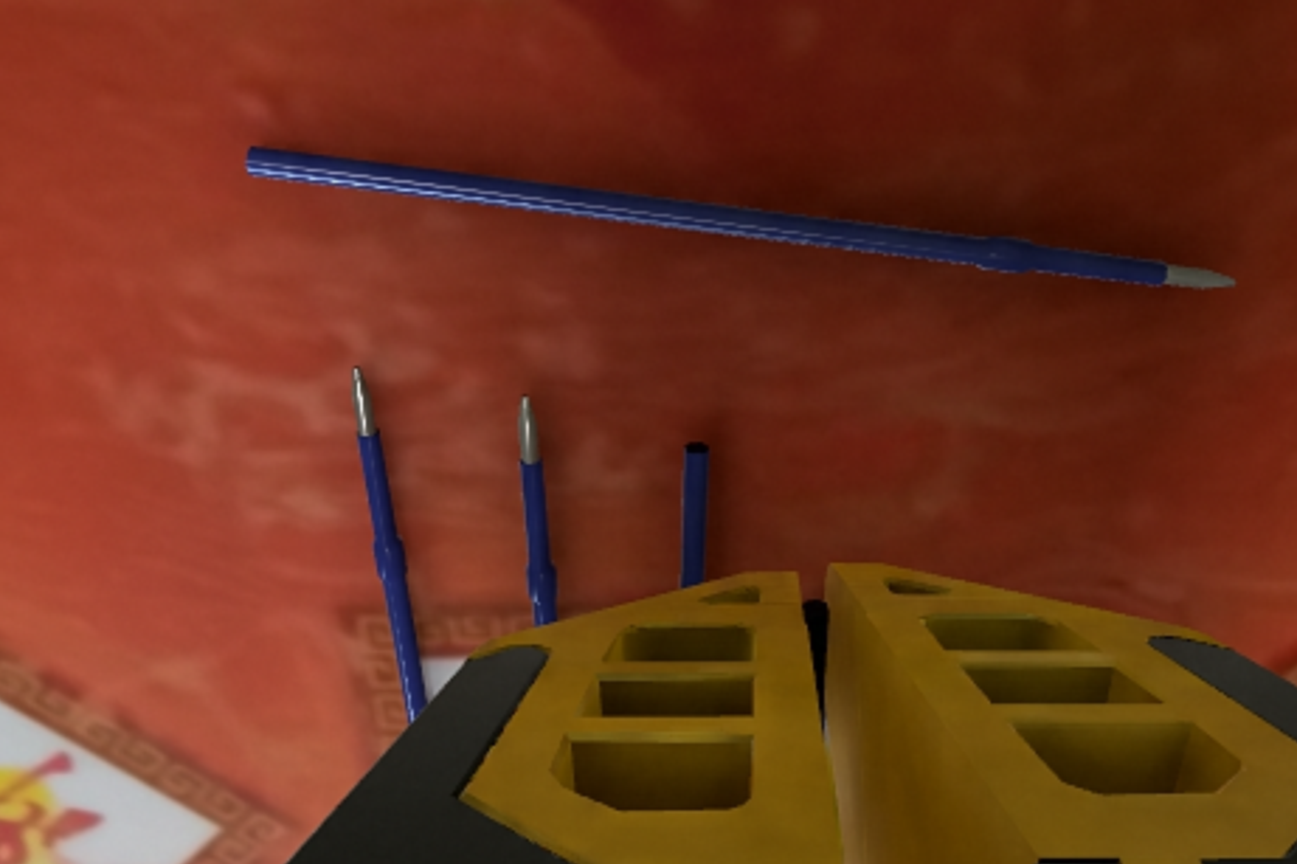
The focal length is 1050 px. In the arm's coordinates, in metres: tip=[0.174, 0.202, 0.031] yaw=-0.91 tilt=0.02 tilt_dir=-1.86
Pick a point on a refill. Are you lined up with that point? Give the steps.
Refill: at (538, 530)
Spot straight below the gripper: (794, 497)
Gap right in the picture ≈ -0.032 m
Gap up in the picture ≈ -0.003 m
Picture right, in the arm's axes = (cos(yaw), sin(yaw)) = (cos(-0.91), sin(-0.91)) = (0.614, -0.790)
Picture up, in the arm's axes = (-sin(yaw), cos(yaw)) = (0.790, 0.614)
Move = gap right × picture right + gap up × picture up = -0.032 × (0.614, -0.790) + (-0.003) × (0.790, 0.614) = (-0.022, 0.023) m
Target = tip + move = (0.174, 0.202) + (-0.022, 0.023) = (0.152, 0.225) m
Length of the move = √((-0.022)² + 0.023²) = 0.032 m
Lined up (within 0.02 m)? 0.032 ≥ 0.02, so no
